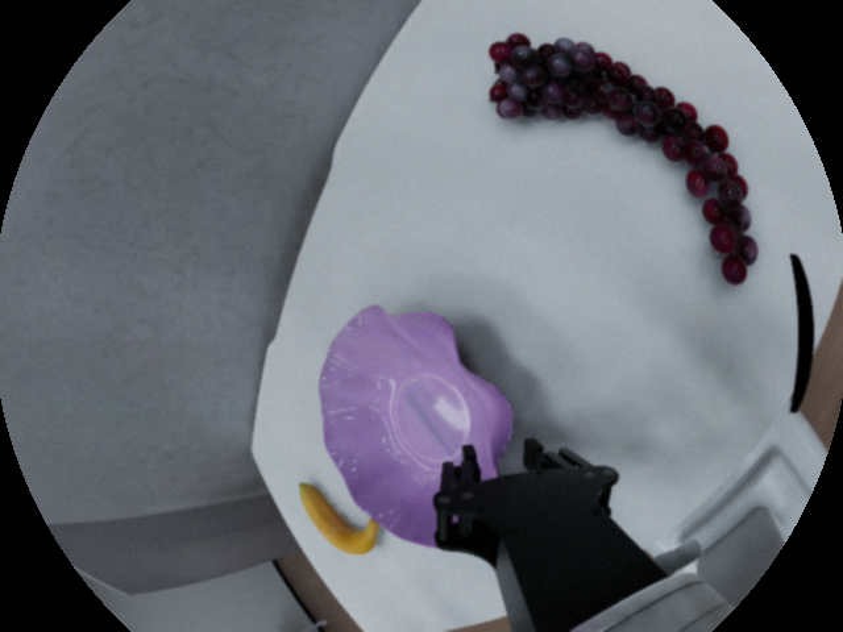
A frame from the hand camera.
<question>How far is the yellow banana from the end of the gripper fingers?
1. 1411 mm 2. 693 mm 3. 341 mm 4. 167 mm</question>
<answer>3. 341 mm</answer>
<question>Determine the lateral and vertical displacement of the end effector required to align it with the spot at pixel (352, 136) in the gripper's own frame.
1. 158 mm to the left / 368 mm up 2. 158 mm to the right / 368 mm up 3. 158 mm to the left / 368 mm down 4. 158 mm to the right / 368 mm down</question>
<answer>1. 158 mm to the left / 368 mm up</answer>
<question>Sideways distance, fingertips to the spot at pixel (397, 210)?
1. 81 mm to the left 2. 81 mm to the right</question>
<answer>1. 81 mm to the left</answer>
<question>Is the spot at pixel (385, 188) positioned less than 200 mm from the arm's fingertips?
1. Yes 2. No</question>
<answer>2. No</answer>
